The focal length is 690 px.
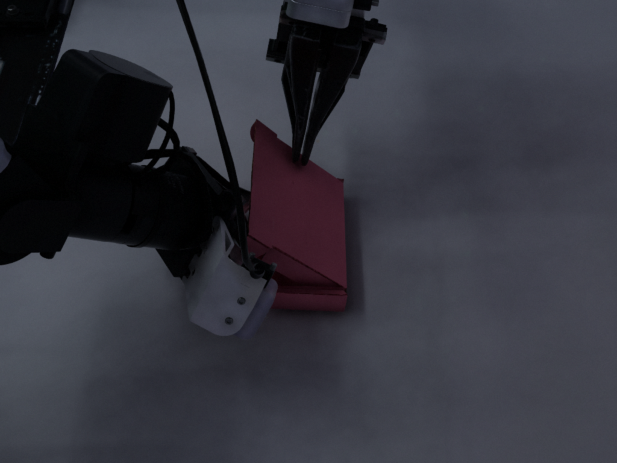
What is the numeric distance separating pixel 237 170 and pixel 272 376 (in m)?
0.221

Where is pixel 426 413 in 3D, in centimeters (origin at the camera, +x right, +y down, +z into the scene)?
(8.8, 13.6, 51.9)

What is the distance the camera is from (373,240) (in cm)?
62.0

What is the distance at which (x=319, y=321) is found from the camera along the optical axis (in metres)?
0.565

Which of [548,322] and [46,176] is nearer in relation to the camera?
[46,176]

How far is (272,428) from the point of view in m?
0.506

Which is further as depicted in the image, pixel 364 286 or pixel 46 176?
pixel 364 286

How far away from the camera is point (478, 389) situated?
53.3 cm

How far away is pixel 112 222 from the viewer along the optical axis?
1.521 ft

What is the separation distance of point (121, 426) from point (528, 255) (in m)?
0.370

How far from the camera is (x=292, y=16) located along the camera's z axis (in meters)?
0.453

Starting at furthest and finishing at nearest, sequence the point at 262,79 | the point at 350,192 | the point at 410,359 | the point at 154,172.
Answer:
the point at 262,79 > the point at 350,192 > the point at 410,359 > the point at 154,172

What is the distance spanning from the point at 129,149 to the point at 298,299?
0.189 m

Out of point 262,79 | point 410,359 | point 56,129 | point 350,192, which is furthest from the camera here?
point 262,79

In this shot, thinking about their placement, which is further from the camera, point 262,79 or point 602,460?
point 262,79

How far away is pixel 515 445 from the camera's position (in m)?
0.506

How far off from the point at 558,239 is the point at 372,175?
0.594 ft

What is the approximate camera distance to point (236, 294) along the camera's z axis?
0.467 m

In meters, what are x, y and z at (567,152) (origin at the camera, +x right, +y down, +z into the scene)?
(0.262, -0.080, 0.703)

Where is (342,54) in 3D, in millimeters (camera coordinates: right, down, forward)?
(25, -130, 512)

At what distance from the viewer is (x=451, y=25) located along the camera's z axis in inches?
32.82

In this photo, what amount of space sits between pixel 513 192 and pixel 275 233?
26.7cm

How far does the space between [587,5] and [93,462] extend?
776mm
